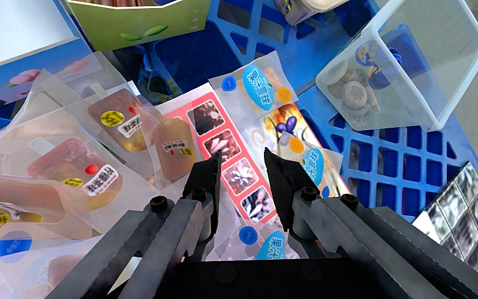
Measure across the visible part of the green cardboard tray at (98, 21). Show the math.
True span: about 14.5 cm
Opposite edges: (80, 26), (205, 26)
Span in pixels = 205 - 80 = 125 px
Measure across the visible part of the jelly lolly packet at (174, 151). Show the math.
True span: about 7.1 cm
Opposite edges: (162, 104), (182, 177)
Span in pixels = sqrt((182 - 162)^2 + (177 - 104)^2) = 76 px
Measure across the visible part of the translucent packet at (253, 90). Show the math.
True span: about 7.0 cm
Opposite edges: (242, 66), (265, 115)
Span in pixels = sqrt((265 - 242)^2 + (115 - 66)^2) = 54 px
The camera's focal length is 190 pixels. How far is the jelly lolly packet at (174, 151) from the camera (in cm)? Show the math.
Depth = focal length * true span / span in pixels = 190 * 7.1 / 76 = 17.8 cm
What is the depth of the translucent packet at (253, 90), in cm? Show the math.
Depth = focal length * true span / span in pixels = 190 * 7.0 / 54 = 24.6 cm
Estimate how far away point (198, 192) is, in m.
0.070
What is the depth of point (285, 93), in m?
0.271
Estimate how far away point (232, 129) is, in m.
0.236
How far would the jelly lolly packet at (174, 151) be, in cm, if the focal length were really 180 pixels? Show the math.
Depth = focal length * true span / span in pixels = 180 * 7.1 / 76 = 16.8 cm
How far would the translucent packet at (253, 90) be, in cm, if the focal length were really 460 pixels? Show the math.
Depth = focal length * true span / span in pixels = 460 * 7.0 / 54 = 59.6 cm
